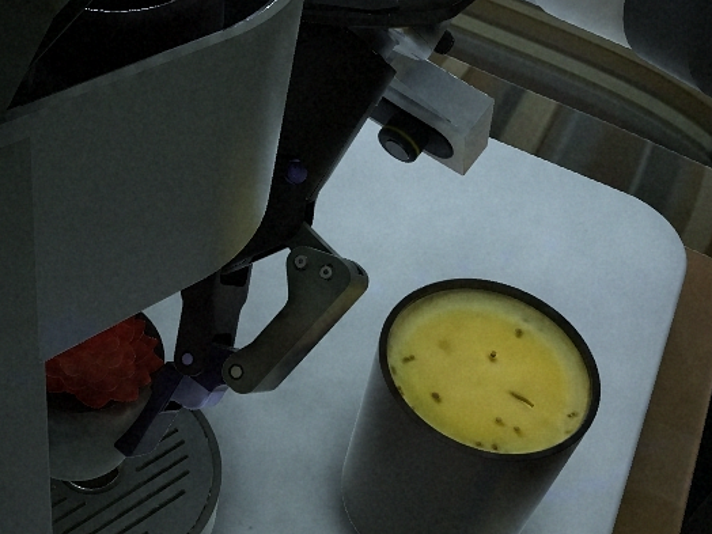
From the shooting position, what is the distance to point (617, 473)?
53.0cm

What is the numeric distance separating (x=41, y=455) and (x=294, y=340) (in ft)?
0.326

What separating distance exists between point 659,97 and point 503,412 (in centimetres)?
84.4

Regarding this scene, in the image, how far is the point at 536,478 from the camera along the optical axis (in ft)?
1.367

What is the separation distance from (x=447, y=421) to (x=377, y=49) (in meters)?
0.140

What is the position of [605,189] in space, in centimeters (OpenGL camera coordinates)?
(15.3, 4.7, -67.3)

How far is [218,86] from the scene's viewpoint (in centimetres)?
25.5

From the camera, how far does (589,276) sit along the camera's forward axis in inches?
24.37

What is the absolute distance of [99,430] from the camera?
0.381 meters

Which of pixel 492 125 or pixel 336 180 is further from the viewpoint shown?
pixel 492 125

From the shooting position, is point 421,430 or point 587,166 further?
point 587,166

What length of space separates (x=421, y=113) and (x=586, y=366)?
0.121 metres

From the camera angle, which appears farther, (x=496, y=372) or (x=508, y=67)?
(x=508, y=67)

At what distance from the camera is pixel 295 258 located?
1.232 feet

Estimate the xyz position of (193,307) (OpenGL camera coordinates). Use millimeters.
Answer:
(-57, -14, -385)

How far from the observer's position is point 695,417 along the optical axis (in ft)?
2.023

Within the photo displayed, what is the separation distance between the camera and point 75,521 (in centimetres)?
43.0
